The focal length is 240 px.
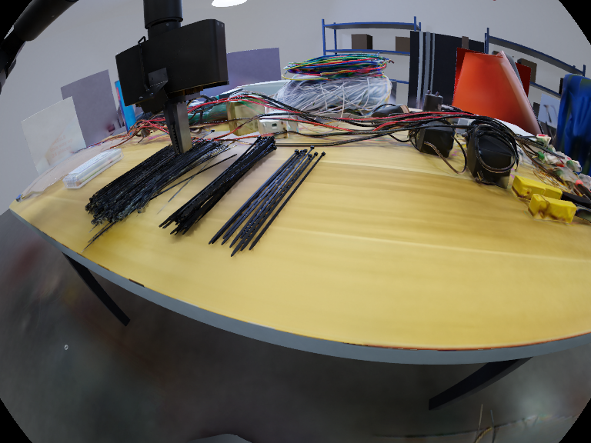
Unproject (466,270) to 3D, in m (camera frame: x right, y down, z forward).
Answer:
(0.126, 0.036, 0.141)

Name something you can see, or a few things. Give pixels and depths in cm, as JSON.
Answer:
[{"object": "black power adapter", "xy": [492, 148], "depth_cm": 22.6}]

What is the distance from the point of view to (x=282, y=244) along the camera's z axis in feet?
0.59

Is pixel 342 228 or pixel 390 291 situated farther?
pixel 342 228

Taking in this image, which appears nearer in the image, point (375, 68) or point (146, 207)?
point (146, 207)

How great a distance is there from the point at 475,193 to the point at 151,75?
401 millimetres

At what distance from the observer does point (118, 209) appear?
22.6 centimetres

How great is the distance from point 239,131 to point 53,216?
1.273ft

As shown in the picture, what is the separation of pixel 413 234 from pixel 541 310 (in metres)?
0.13

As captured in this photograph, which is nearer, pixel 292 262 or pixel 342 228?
pixel 292 262

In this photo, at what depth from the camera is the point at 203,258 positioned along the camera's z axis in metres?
0.17

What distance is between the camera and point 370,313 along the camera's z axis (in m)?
0.13

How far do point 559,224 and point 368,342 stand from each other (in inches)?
11.89

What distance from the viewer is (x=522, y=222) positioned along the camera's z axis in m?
0.18

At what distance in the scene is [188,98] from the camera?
0.745ft

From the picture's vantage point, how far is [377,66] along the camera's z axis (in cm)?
43.7

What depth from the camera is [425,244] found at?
167mm

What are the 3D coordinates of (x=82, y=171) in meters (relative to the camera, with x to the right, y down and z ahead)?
(-0.429, -0.100, 0.335)
